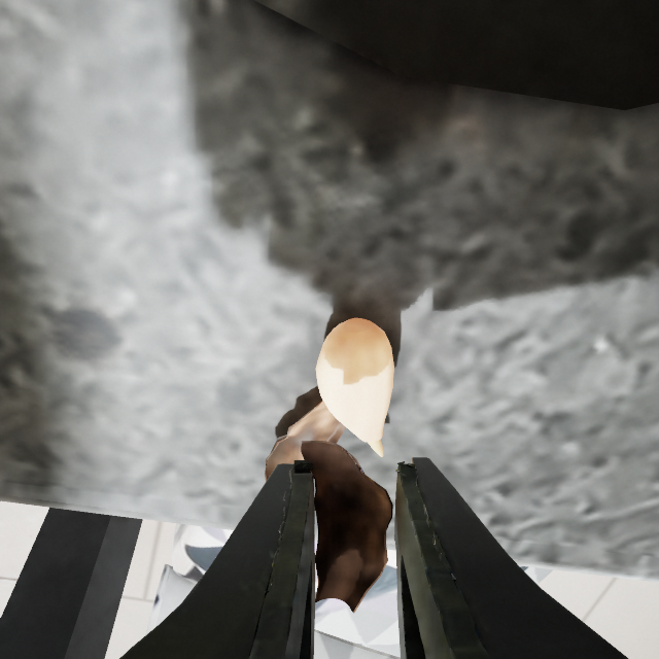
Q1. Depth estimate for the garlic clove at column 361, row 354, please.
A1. 11.5cm

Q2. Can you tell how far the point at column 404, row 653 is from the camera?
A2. 8.5cm

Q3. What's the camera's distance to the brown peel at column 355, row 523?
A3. 9.8cm

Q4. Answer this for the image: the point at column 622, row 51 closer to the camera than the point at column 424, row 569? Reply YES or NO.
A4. NO

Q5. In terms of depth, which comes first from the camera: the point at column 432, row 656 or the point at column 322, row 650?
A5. the point at column 432, row 656

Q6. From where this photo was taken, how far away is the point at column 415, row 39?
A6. 9.6cm

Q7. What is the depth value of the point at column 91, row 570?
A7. 47.3cm

